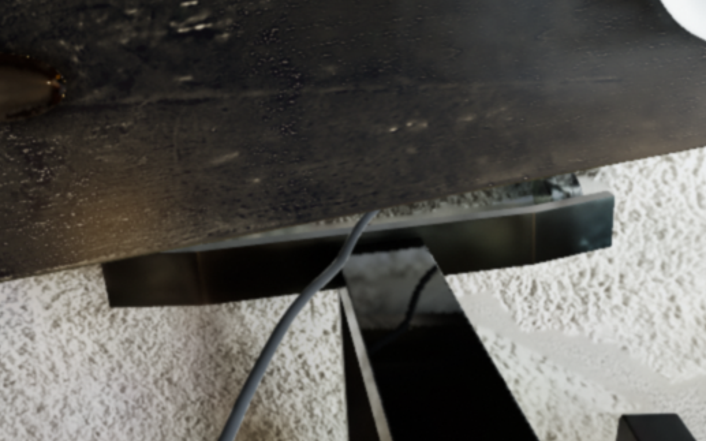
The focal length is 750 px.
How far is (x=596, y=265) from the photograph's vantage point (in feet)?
3.530

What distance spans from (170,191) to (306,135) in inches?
4.11

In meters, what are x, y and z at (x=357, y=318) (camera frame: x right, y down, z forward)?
(0.004, 0.092, 0.701)

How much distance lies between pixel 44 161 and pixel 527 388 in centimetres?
83.8

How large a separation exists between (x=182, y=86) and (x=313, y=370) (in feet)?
2.102

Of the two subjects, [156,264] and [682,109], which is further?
[156,264]

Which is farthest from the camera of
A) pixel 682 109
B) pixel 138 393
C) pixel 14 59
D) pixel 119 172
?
pixel 138 393

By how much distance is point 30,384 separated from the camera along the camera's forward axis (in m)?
1.007

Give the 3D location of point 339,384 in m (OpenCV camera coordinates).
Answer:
(-0.020, 0.236, 1.083)

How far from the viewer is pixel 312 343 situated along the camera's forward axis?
105.1 centimetres

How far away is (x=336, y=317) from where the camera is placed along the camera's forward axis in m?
1.042

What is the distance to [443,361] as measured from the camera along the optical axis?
2.048ft

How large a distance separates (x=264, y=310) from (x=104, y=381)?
9.43 inches

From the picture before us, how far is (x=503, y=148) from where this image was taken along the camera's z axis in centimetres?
55.7

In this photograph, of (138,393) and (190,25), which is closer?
(190,25)

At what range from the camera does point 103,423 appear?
41.22 inches

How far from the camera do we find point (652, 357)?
1.152 meters
